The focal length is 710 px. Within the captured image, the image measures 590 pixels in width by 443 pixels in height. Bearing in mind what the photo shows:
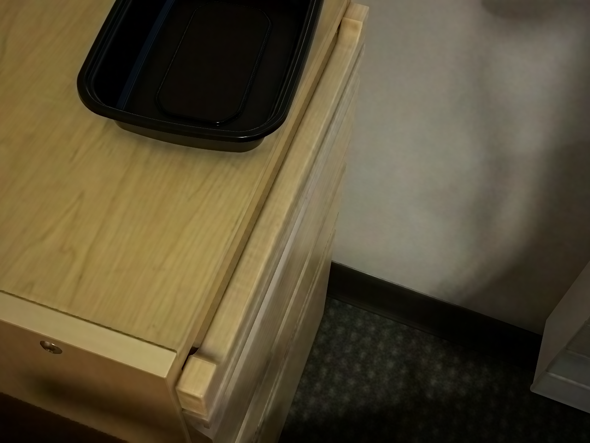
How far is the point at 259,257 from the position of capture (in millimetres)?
505

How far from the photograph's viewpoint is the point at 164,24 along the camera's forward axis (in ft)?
1.906

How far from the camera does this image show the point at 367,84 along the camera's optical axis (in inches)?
33.06

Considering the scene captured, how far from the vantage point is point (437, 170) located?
0.912m

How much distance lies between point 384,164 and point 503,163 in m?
0.158

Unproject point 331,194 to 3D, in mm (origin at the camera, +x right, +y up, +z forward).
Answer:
(41, 30, 798)

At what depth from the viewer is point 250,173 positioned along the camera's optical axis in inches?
19.77

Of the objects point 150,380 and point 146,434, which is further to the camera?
point 146,434

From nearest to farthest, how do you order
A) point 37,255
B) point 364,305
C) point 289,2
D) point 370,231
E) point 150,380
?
point 150,380
point 37,255
point 289,2
point 370,231
point 364,305

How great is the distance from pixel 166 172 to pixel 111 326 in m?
0.121

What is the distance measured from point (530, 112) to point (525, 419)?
23.58 inches

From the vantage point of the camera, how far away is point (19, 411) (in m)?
0.640

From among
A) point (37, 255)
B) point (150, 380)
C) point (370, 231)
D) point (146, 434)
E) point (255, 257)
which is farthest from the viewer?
point (370, 231)

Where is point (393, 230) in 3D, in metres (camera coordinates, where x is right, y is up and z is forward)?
(0.148, -0.013, 1.053)

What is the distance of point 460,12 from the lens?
2.337ft

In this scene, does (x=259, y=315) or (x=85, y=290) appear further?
(x=259, y=315)

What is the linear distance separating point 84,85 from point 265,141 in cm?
13.2

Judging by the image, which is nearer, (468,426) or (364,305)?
(468,426)

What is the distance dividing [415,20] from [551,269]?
436mm

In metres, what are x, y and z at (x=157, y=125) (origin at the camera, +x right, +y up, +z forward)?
(-0.090, 0.063, 0.465)

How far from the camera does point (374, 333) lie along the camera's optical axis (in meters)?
1.237

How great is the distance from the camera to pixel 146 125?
1.530 ft
